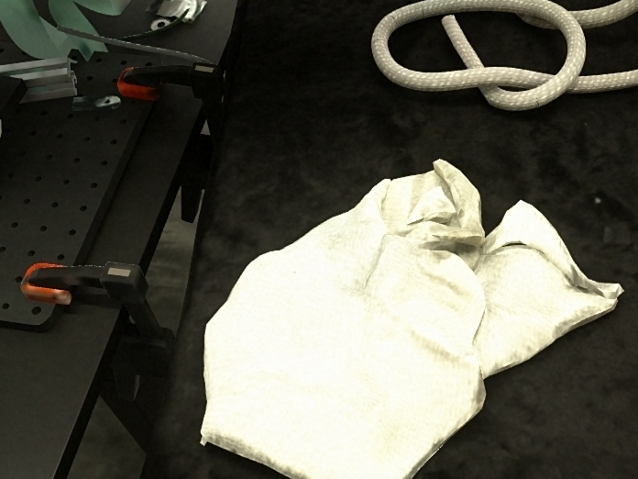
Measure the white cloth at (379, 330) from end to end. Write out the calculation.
Actual size ≈ 22.3 cm
Endpoints: (237, 454), (527, 203)
Size in pixels = √((527 - 237)² + (454 - 203)²) = 384 px
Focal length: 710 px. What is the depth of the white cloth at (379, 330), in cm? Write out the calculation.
Distance from the camera = focal length · actual size / size in pixels = 710 · 22.3 / 384 = 41.2 cm
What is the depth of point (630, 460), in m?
0.39
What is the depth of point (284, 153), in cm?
51.7
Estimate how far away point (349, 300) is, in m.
0.41
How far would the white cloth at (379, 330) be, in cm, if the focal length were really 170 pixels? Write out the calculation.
Distance from the camera = focal length · actual size / size in pixels = 170 · 22.3 / 384 = 9.9 cm
